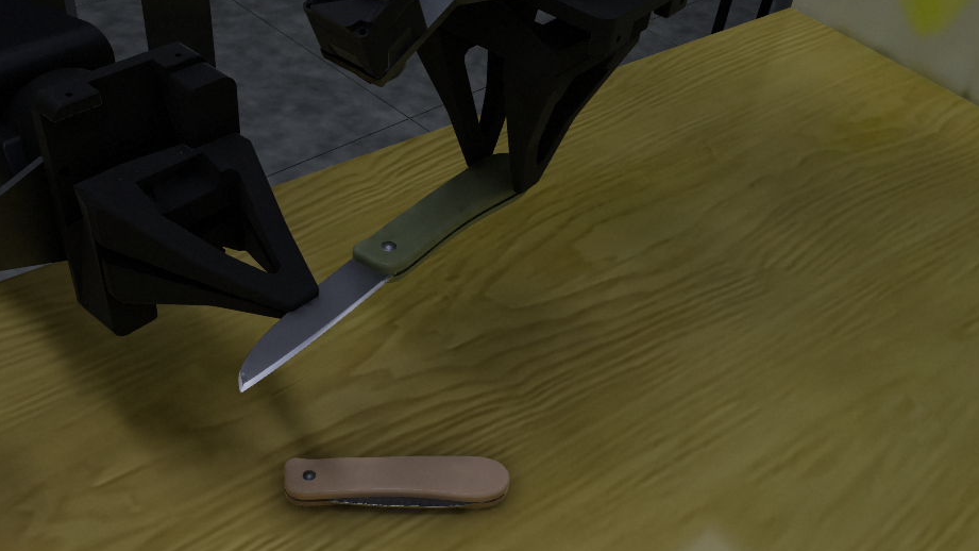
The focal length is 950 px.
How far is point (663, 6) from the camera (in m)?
0.34
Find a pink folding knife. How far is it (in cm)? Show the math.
Pixel: (401, 477)
Opposite edges: (285, 482), (508, 482)
Apparent size = 508 - 285 = 223 px
Real size ≈ 9.9 cm
Distance from the camera = focal length · real size / apparent size = 950 · 9.9 / 223 = 42.2 cm
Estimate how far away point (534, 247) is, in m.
0.58
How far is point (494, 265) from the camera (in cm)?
55.9
